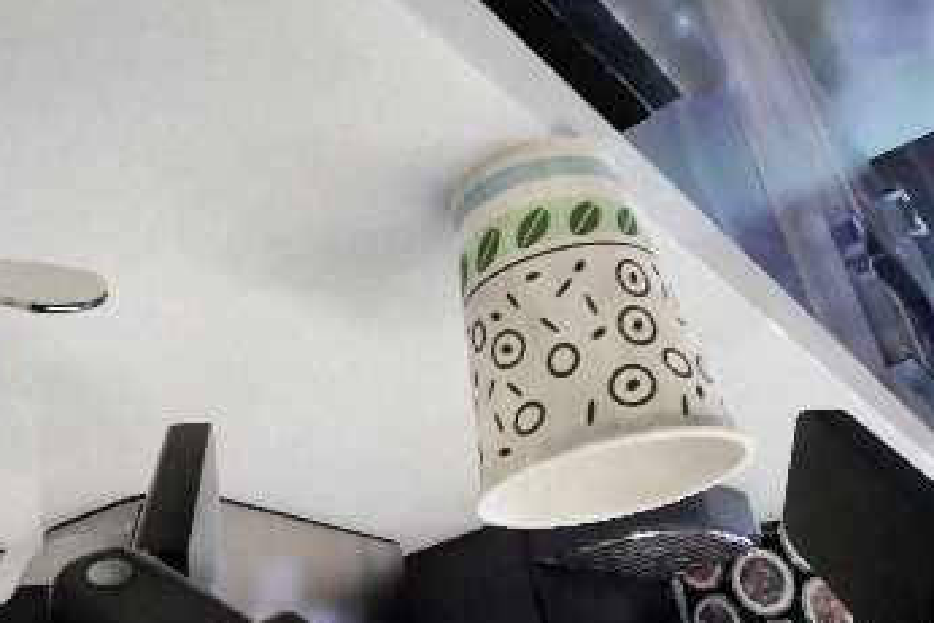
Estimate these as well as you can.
[INFO] the patterned paper cup tip-to-tip length: 13.2 centimeters
[INFO] width of the patterned paper cup in scene: 7.1 centimeters
[INFO] further back: the metal spoon or the patterned paper cup: the patterned paper cup
